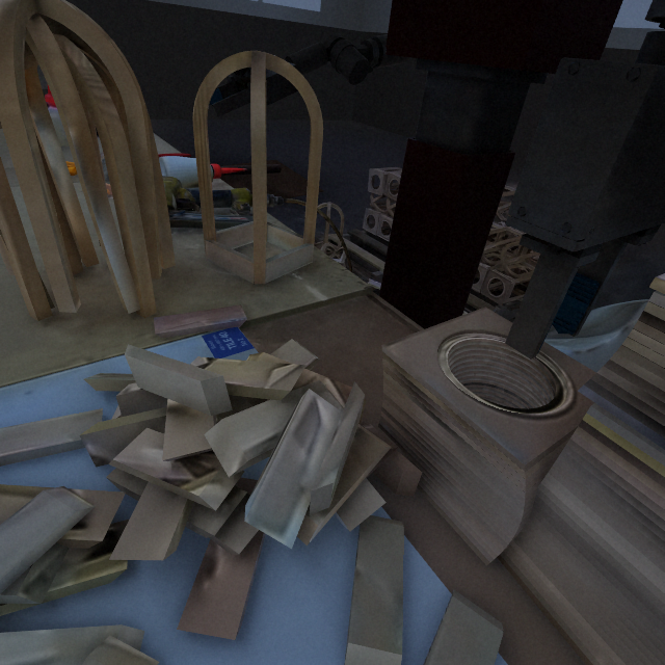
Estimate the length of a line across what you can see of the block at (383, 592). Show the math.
Real span ≈ 3.0 cm
Edges: (352, 589), (403, 594)
Span in the image = √((403 − 352)² + (594 − 589)²) = 51 px
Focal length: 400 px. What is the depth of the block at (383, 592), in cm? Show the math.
Distance from the camera = focal length × real span / span in the image = 400 × 3.0 / 51 = 23.5 cm
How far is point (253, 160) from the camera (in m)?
0.449
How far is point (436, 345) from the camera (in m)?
0.310
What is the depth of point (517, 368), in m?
0.334
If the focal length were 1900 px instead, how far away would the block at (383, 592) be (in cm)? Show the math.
Distance from the camera = focal length × real span / span in the image = 1900 × 3.0 / 51 = 111.8 cm
